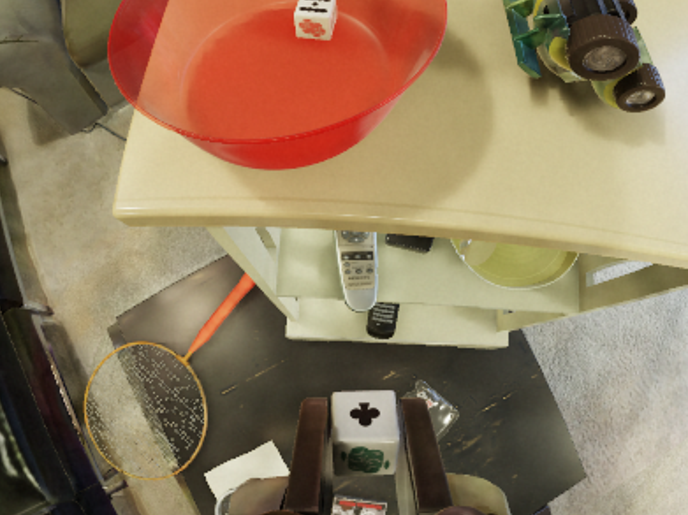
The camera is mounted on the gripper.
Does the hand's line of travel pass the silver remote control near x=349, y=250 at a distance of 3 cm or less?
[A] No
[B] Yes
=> [A] No
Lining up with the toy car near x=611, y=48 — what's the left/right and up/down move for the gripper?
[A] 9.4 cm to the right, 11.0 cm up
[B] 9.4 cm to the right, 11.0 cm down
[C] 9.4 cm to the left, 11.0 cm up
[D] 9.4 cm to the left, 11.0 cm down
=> [A] 9.4 cm to the right, 11.0 cm up
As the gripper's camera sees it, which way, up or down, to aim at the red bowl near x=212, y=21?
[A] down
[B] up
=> [B] up
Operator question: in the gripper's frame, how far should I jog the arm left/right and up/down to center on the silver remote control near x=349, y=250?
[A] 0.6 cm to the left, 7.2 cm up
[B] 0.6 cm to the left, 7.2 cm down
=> [B] 0.6 cm to the left, 7.2 cm down
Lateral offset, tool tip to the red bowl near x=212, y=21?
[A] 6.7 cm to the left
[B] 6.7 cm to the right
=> [A] 6.7 cm to the left
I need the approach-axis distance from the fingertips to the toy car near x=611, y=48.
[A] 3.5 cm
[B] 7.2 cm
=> [B] 7.2 cm
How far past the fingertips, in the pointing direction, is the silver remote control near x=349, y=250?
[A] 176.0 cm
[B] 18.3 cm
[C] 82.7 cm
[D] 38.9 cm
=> [D] 38.9 cm
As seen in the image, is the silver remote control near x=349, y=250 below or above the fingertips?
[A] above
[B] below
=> [A] above
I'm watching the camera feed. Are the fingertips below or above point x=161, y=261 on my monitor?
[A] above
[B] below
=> [B] below
